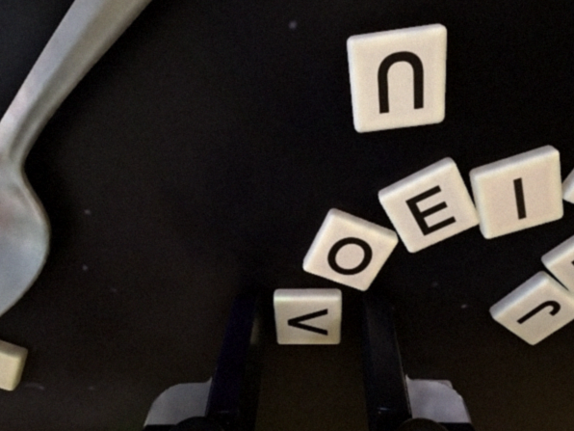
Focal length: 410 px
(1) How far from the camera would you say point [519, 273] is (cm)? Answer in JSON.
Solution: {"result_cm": 10.6}
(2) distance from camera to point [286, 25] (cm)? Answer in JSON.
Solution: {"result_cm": 8.0}
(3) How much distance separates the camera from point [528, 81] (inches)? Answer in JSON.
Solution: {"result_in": 3.2}
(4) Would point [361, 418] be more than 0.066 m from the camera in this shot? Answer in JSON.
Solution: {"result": true}
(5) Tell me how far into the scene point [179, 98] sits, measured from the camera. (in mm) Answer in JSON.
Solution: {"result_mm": 89}
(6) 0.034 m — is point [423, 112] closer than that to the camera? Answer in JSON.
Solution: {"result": false}
